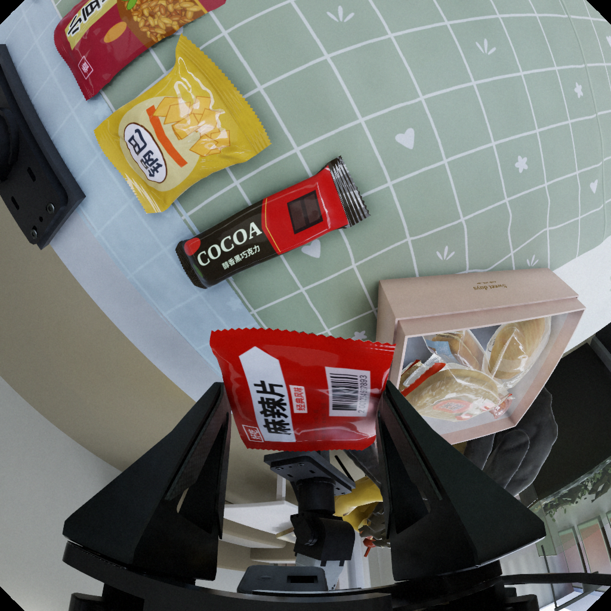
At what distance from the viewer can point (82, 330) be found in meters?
1.253

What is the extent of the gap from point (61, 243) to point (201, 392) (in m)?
0.232

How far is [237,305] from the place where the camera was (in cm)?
24.4

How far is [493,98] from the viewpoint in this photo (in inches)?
5.52

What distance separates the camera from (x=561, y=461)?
1.030 meters

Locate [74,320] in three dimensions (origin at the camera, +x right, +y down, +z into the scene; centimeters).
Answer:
(-126.8, 8.4, 121.5)

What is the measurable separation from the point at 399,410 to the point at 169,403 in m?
1.847

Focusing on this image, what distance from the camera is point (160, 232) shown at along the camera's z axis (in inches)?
7.98

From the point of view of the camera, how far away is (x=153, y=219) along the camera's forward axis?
19.6cm

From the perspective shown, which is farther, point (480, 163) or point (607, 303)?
point (607, 303)

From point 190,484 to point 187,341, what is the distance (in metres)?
0.226

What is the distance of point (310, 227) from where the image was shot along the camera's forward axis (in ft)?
0.614

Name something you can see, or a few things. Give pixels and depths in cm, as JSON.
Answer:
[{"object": "yellow snack packet", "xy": [173, 115], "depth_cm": 12.5}, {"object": "round rice cracker packet", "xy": [471, 388], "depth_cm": 19.2}, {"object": "chocolate bar", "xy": [328, 212], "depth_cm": 18.1}, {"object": "red snack sachet", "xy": [299, 379], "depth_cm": 9.4}]

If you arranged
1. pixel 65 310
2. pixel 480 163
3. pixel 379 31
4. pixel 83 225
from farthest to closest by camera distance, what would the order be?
1. pixel 65 310
2. pixel 83 225
3. pixel 480 163
4. pixel 379 31

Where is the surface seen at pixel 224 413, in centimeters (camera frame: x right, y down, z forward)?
(-3.0, 3.9, 9.7)

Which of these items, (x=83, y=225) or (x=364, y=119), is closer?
(x=364, y=119)

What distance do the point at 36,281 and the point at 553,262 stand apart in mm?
1918

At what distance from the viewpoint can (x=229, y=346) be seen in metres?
0.092
